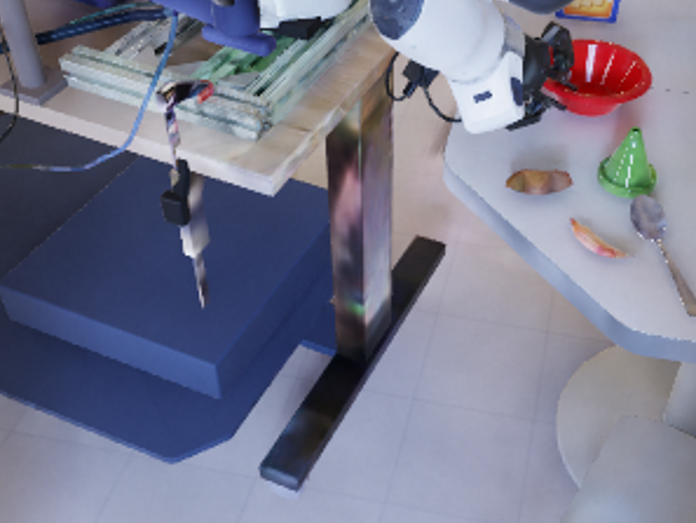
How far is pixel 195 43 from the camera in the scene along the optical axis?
4.099ft

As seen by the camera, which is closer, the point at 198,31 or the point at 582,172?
the point at 582,172

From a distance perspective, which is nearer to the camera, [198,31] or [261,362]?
[198,31]

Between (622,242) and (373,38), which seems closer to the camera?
(622,242)

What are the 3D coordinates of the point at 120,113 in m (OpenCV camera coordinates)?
(-0.271, -0.178, 1.132)

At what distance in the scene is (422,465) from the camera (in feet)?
5.27

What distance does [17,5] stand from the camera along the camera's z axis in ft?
3.55

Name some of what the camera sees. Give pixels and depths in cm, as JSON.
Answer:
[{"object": "brown packet", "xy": [537, 179], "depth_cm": 99.7}, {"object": "thick cord", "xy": [48, 34], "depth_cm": 117.6}, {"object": "silver spoon", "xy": [643, 209], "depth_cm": 96.5}, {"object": "green cone funnel", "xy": [622, 179], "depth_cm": 99.9}]

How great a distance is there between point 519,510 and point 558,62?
0.81 metres

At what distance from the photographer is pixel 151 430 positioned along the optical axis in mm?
1512

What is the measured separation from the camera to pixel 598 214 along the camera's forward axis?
0.98 m

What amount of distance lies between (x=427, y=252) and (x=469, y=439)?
0.39 meters

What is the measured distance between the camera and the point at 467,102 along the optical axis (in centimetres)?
95.0

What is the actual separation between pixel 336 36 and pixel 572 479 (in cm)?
87.5

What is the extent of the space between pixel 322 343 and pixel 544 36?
79.8 cm

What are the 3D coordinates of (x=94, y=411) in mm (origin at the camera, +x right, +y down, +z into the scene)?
(-411, 246, 1544)

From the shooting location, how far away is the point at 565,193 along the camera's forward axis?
1012 mm

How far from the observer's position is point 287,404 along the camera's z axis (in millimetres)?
1721
